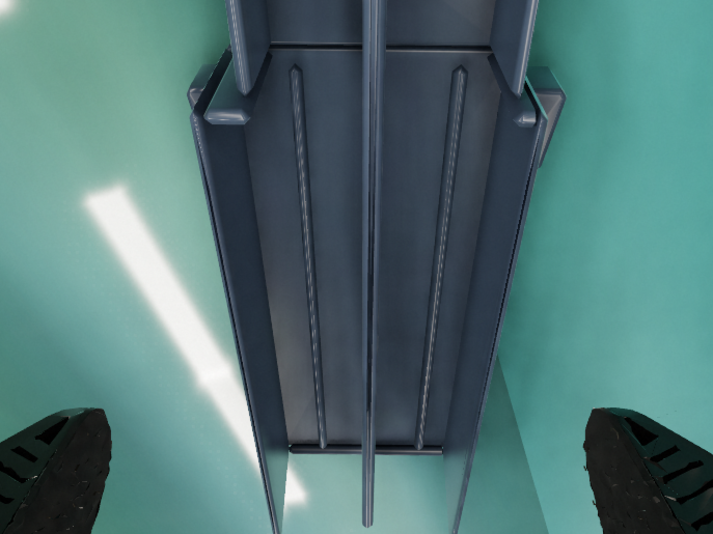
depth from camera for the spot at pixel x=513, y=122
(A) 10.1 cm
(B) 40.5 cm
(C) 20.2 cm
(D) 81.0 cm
A
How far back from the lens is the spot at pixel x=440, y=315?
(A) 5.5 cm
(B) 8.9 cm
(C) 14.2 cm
C
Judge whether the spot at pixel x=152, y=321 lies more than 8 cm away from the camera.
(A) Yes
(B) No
A
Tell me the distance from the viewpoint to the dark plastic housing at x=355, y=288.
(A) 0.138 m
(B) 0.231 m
A
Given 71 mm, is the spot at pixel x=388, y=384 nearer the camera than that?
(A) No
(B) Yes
A
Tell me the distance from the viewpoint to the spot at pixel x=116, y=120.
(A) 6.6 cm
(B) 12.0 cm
B
